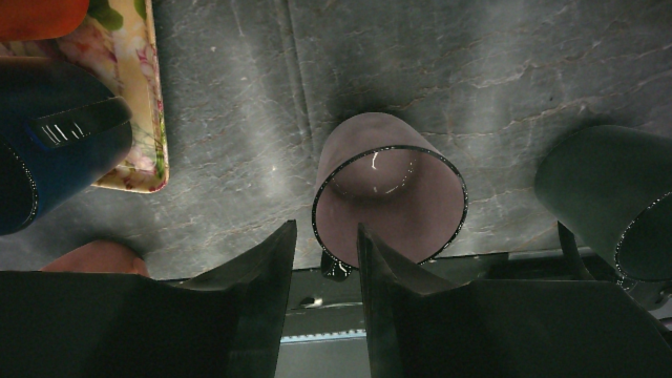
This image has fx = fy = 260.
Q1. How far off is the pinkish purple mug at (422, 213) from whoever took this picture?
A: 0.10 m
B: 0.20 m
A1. B

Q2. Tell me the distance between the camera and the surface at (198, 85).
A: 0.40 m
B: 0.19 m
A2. B

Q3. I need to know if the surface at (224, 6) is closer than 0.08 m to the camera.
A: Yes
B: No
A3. B

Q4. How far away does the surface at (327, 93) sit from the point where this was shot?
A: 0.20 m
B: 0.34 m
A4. A

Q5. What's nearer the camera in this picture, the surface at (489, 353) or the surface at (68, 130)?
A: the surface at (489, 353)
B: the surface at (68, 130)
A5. A

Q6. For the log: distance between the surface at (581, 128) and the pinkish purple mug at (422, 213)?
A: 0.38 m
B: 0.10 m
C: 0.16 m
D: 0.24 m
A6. C

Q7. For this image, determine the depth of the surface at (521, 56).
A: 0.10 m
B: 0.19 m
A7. B

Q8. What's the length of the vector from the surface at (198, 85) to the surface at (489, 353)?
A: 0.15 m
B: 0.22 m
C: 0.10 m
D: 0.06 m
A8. B

